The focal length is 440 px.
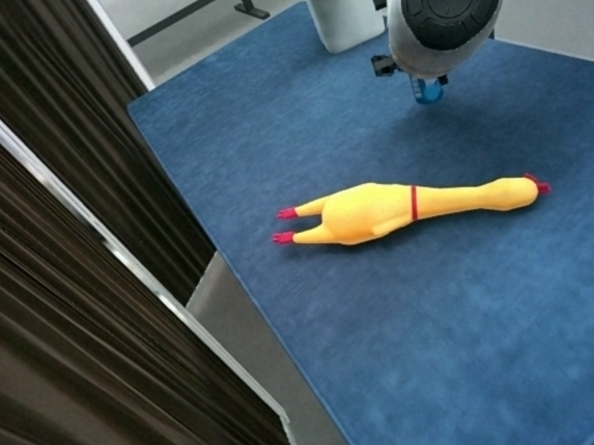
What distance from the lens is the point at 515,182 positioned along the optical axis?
18.72 inches

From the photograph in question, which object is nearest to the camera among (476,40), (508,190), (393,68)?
(476,40)

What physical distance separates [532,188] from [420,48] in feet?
0.785

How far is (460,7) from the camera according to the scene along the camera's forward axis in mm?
301

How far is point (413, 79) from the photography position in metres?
0.625

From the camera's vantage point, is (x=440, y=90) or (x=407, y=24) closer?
(x=407, y=24)

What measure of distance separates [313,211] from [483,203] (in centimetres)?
21.0

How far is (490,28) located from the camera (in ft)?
1.031

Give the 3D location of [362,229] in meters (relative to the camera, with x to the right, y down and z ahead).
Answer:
(0.077, 0.007, 0.508)

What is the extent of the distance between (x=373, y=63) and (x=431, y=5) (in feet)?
0.826

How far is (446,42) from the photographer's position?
0.316m

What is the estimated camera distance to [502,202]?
0.478m

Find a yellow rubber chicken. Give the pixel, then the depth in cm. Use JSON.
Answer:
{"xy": [389, 211], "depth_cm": 50.0}

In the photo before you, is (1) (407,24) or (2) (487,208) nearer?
(1) (407,24)

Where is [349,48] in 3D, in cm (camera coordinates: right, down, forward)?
(11.5, -37.9, 92.9)

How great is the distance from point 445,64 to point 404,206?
0.601ft

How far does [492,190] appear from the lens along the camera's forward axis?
1.578 ft

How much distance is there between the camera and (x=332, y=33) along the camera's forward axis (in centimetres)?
90.4
